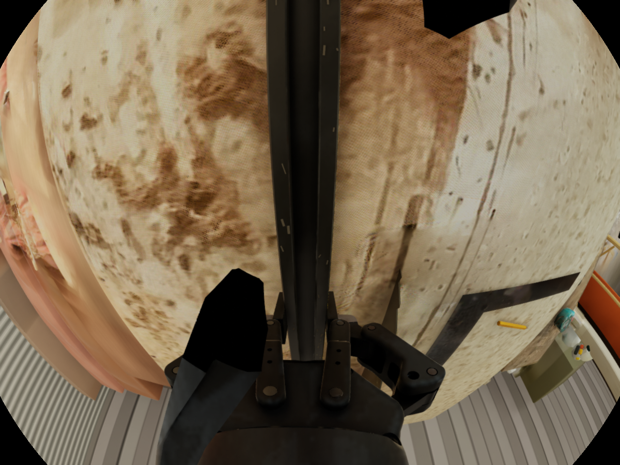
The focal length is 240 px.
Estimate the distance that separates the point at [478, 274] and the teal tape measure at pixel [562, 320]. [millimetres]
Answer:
650
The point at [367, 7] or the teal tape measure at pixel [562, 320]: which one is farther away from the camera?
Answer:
teal tape measure at pixel [562, 320]
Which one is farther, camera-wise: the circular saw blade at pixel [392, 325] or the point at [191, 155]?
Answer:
circular saw blade at pixel [392, 325]
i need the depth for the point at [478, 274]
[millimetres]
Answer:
191
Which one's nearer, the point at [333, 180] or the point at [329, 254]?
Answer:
point at [333, 180]
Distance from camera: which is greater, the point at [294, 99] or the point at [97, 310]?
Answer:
point at [97, 310]
